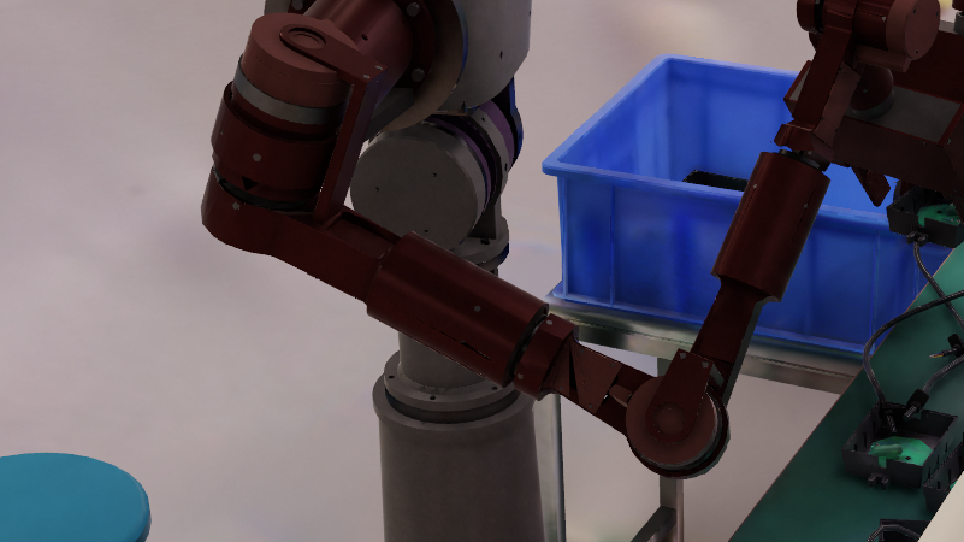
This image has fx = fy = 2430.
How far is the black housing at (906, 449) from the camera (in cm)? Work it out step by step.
Actual size ≈ 8.2 cm
Edges: (848, 438), (942, 457)
Apparent size = √((942 − 848)² + (457 − 438)²) = 96 px
Depth = focal length × actual size ÷ apparent size = 2430 × 8.2 ÷ 96 = 207.6 cm
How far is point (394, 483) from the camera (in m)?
2.393
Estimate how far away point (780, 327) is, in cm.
262.4
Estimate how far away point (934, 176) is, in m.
2.044
